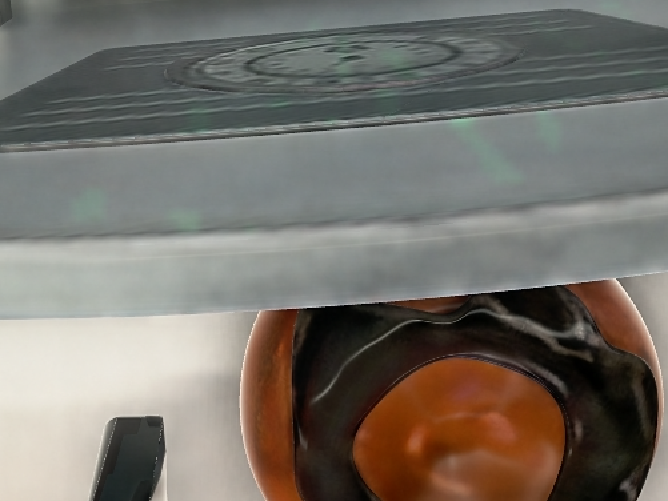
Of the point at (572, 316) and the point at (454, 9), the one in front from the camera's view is the point at (572, 316).
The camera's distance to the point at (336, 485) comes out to 16.3 centimetres.
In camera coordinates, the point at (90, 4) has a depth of 36.9 centimetres.
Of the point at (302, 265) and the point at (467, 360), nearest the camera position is the point at (302, 265).
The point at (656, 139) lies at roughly 15.0 centimetres from the camera.
